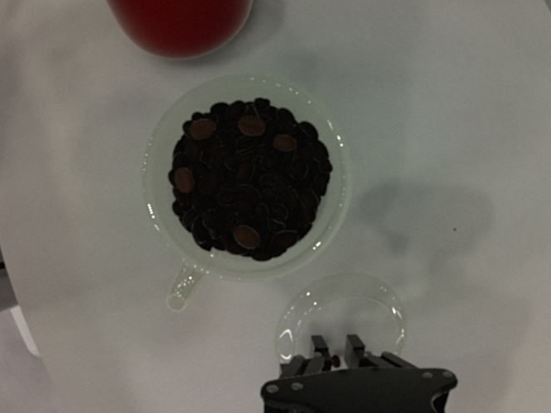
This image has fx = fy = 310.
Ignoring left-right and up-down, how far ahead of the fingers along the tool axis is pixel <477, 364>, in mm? ~17 mm
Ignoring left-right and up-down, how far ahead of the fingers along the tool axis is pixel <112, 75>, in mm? ~14 mm
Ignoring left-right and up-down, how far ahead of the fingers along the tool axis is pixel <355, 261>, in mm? ~16 mm
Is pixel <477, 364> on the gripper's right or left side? right
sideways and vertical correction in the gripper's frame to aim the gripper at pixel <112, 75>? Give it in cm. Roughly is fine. left 15 cm, up 18 cm
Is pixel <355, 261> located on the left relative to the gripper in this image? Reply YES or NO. NO
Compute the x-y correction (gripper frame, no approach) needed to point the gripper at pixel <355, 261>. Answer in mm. right 16 mm, up 53 mm
